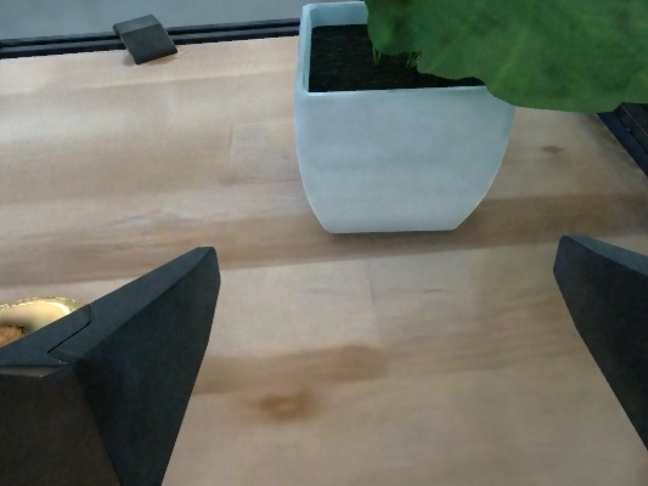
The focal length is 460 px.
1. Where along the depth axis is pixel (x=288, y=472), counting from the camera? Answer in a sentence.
The camera is 12.4 centimeters from pixel (x=288, y=472).
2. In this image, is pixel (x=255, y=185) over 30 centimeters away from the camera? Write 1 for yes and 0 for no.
0
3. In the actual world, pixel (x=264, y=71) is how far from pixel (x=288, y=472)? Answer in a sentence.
That's roughly 21.3 centimeters.
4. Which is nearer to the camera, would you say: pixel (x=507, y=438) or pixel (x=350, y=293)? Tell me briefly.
Pixel (x=507, y=438), it seems.
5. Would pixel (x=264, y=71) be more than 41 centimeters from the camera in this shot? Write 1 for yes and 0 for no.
0
